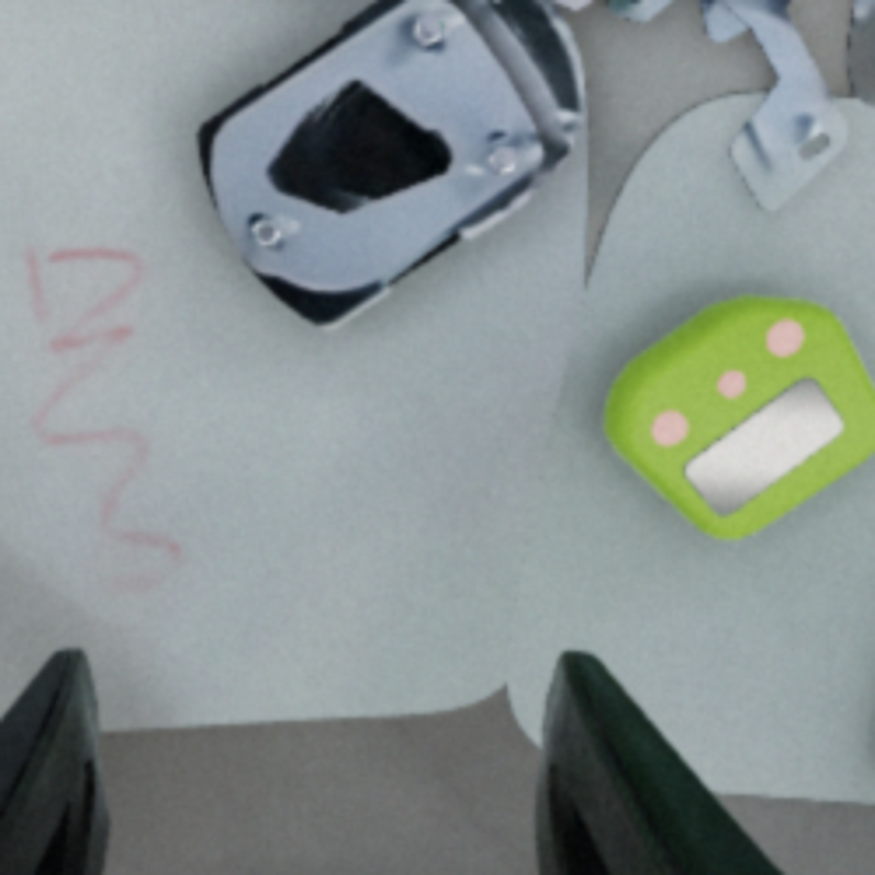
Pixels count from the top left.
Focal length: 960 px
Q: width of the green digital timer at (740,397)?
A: About 2.7 inches.
